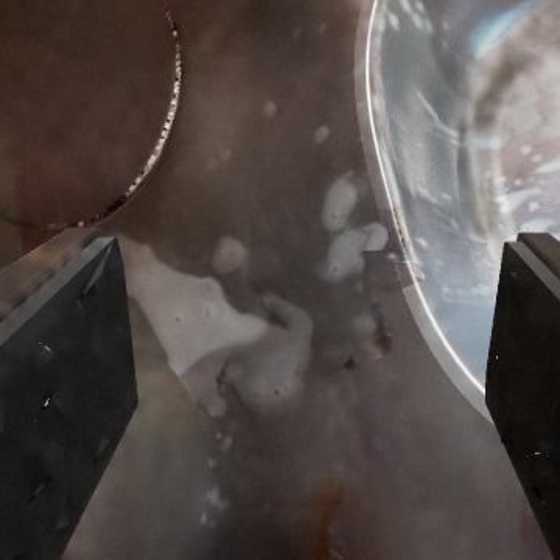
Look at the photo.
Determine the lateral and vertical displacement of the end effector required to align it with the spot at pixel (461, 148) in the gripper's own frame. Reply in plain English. Aligning the claw with the spot at pixel (461, 148) in the gripper frame takes 9.3 centimetres to the right and 3.5 centimetres down.
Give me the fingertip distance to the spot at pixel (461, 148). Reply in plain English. The Euclidean distance from the gripper fingertips to the spot at pixel (461, 148) is 35.2 centimetres.
